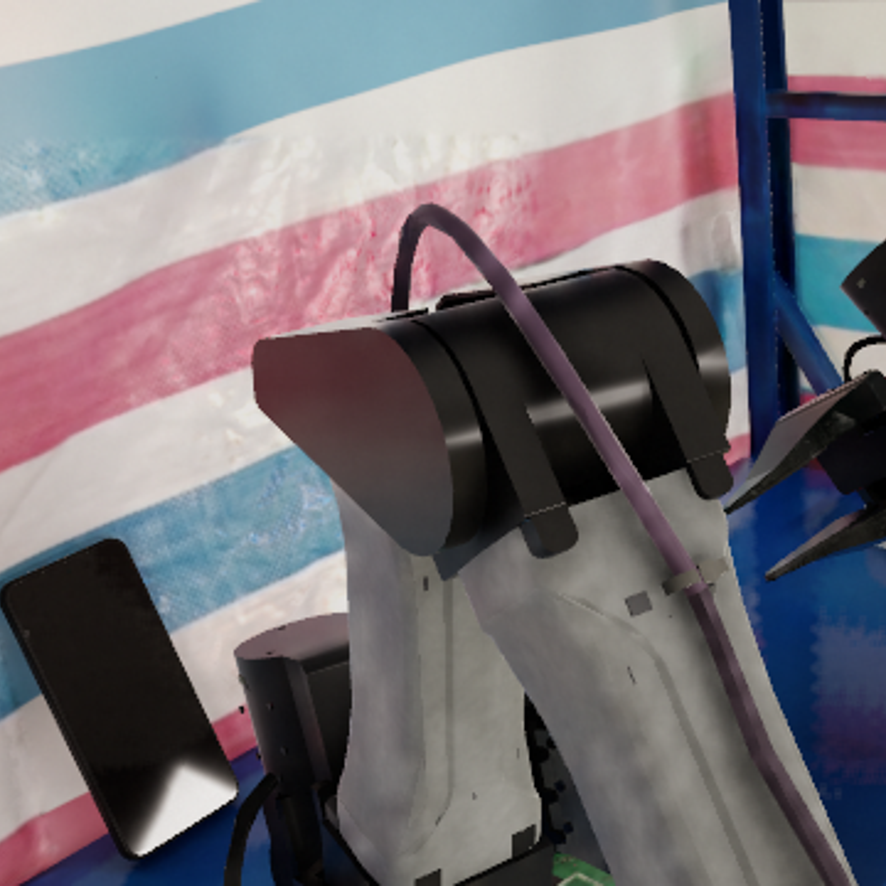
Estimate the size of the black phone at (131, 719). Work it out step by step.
Actual size ≈ 16.4 cm
Edges: (55, 561), (186, 831)
Size in pixels = √((186 − 55)² + (831 − 561)²) = 300 px
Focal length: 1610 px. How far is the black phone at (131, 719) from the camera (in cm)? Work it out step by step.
Depth = focal length × actual size ÷ size in pixels = 1610 × 16.4 ÷ 300 = 88.0 cm
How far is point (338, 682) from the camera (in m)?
0.622
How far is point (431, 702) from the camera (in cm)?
52.9
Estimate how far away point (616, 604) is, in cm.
40.9
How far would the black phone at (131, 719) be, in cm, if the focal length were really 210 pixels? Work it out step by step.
Depth = focal length × actual size ÷ size in pixels = 210 × 16.4 ÷ 300 = 11.5 cm
